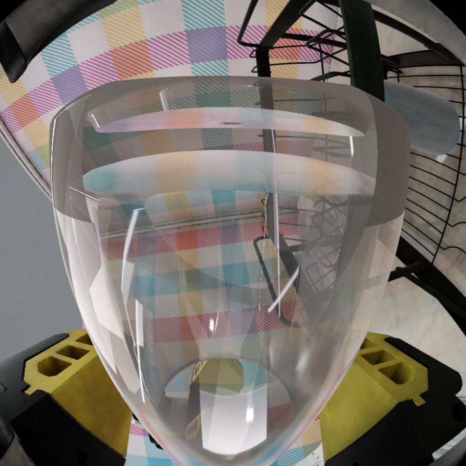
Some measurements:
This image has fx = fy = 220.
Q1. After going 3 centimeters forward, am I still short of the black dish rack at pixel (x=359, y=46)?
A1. no

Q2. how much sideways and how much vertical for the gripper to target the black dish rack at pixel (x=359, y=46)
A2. Move 6.0 centimeters right and 13.6 centimeters up.

